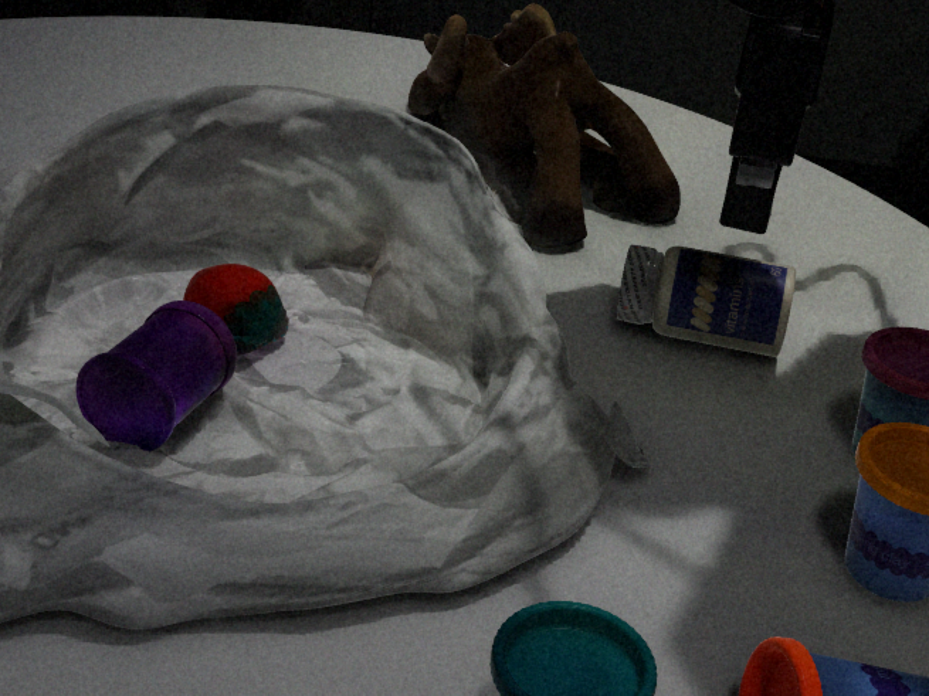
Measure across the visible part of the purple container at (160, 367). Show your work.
True span ≈ 4.2 cm
Opposite edges: (117, 343), (188, 414)
Span in the image = √((188 − 117)² + (414 − 343)²) = 100 px
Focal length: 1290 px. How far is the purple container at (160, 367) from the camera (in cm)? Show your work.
Distance = focal length × true span / span in the image = 1290 × 4.2 / 100 = 54.2 cm
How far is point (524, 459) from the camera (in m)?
0.53
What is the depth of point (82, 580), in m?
0.46
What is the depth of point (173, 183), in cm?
67.0
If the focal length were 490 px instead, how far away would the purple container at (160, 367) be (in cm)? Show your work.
Distance = focal length × true span / span in the image = 490 × 4.2 / 100 = 20.6 cm
